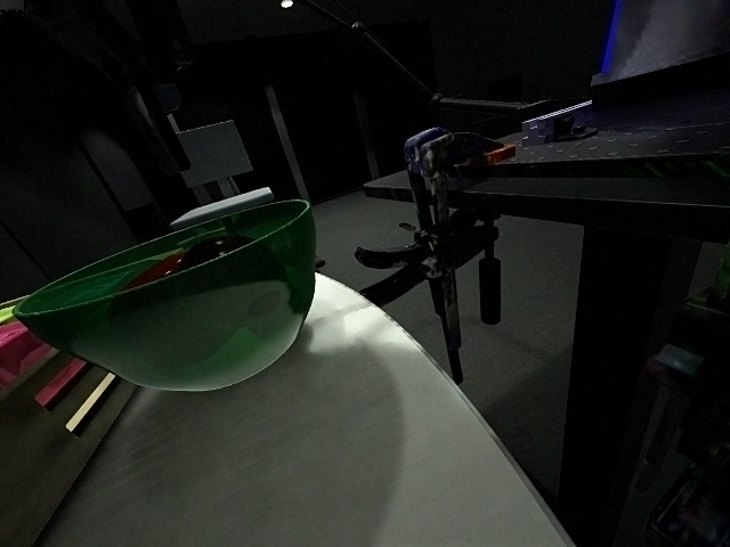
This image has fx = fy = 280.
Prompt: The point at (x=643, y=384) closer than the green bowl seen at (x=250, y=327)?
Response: No

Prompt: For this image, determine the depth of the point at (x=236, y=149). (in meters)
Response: ~1.626 meters

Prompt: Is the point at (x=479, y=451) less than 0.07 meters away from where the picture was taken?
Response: No

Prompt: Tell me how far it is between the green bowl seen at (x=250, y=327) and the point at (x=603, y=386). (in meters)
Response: ~0.374 meters

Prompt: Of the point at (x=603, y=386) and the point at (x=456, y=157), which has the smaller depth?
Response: The point at (x=456, y=157)

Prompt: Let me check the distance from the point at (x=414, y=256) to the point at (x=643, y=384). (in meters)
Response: ~0.270 meters

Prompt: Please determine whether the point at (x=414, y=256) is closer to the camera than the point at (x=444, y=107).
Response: Yes

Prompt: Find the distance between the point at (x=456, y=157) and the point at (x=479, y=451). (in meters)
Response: ~0.227 meters

